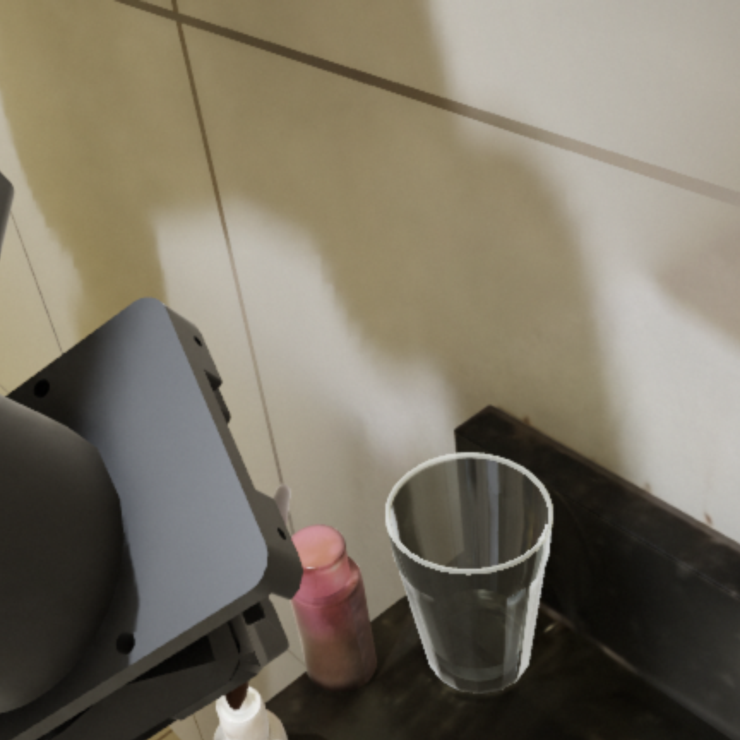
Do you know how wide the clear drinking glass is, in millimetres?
58
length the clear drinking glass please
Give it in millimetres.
105
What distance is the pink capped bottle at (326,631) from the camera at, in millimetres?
463
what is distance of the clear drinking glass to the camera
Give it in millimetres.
475
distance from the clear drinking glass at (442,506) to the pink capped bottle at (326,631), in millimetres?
74
